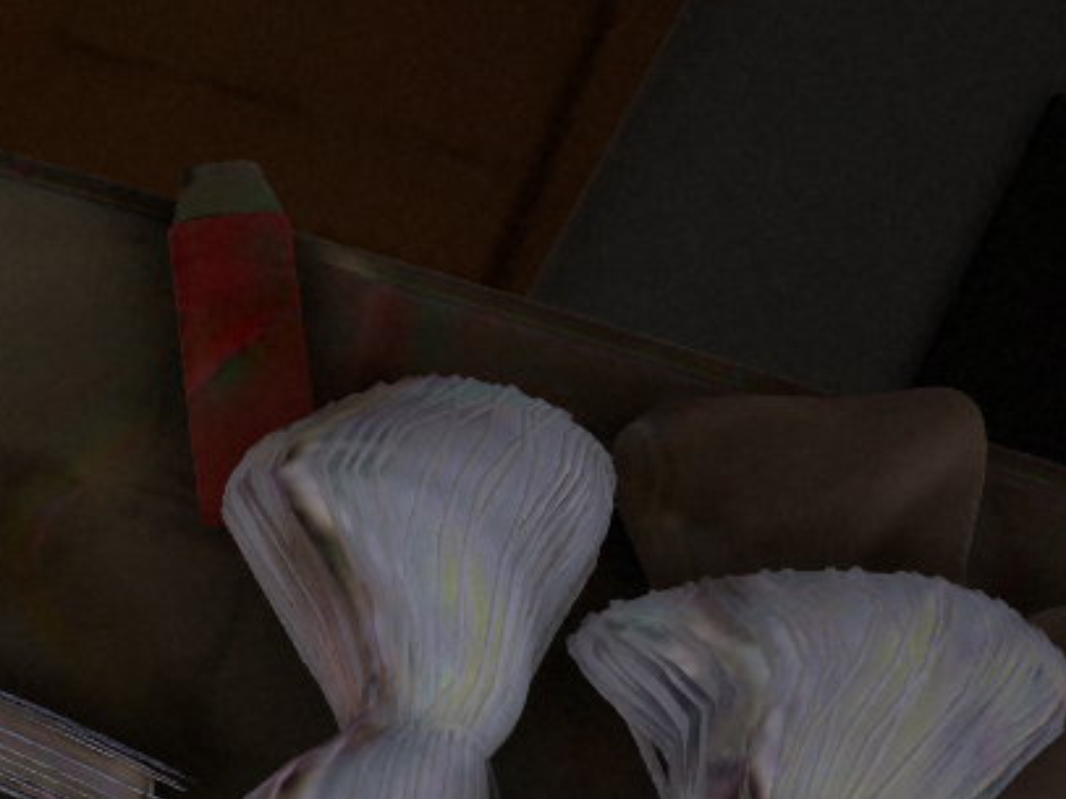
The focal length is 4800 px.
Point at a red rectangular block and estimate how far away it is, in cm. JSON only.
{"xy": [239, 347], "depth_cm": 95.8}
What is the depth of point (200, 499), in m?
0.94
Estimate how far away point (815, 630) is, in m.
0.87
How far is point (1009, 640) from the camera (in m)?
0.88
